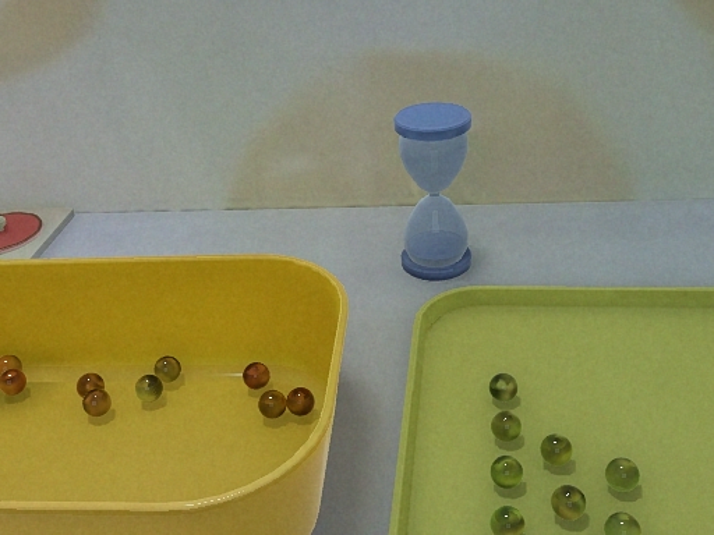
Of the blue sand timer located at <444, 130> and the wooden shape puzzle board located at <52, 215>, the more distant from the viewpoint is the wooden shape puzzle board.
Of the green marble located at <562, 452> and point <28, 404>, the more distant from the viewpoint is point <28, 404>.
The scene depth at point <222, 319> is 39 cm.
Taking depth into account, the wooden shape puzzle board located at <52, 215> and the green marble located at <562, 452> are 40 cm apart.
The distance from the camera to point <67, 427> is 38 cm.
The z-distance from the camera to point <465, 403> is 37 cm.
Between point <28, 404> and point <473, 420>, the distance is 21 cm.
